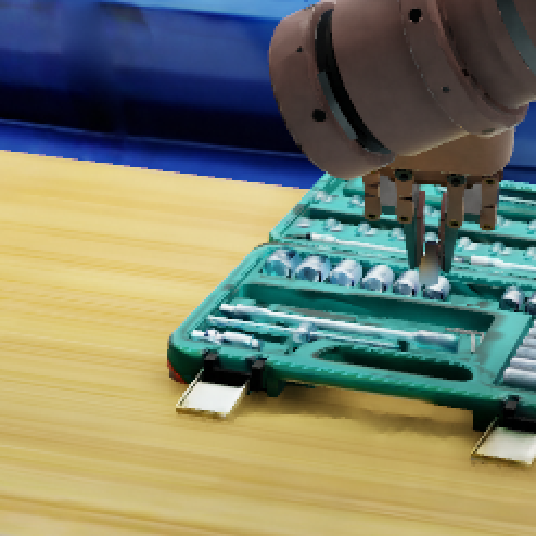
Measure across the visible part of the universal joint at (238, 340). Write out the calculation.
Physical span ≈ 4.2 cm
Opposite edges: (193, 333), (264, 344)
Span in the image = √((264 - 193)² + (344 - 333)²) = 72 px
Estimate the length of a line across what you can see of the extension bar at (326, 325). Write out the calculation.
Physical span ≈ 14.3 cm
Opposite edges: (219, 310), (459, 344)
Span in the image = √((459 - 219)² + (344 - 310)²) = 242 px
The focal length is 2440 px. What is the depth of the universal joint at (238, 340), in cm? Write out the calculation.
Depth = focal length × physical span / span in the image = 2440 × 4.2 / 72 = 142.3 cm
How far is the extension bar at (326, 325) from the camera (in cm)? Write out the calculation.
Depth = focal length × physical span / span in the image = 2440 × 14.3 / 242 = 144.2 cm
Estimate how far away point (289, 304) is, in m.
1.48
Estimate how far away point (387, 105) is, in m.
0.87
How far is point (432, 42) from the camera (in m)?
0.85
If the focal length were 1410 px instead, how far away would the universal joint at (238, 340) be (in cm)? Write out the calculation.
Depth = focal length × physical span / span in the image = 1410 × 4.2 / 72 = 82.2 cm
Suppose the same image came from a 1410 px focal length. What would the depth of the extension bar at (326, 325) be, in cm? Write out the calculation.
Depth = focal length × physical span / span in the image = 1410 × 14.3 / 242 = 83.3 cm
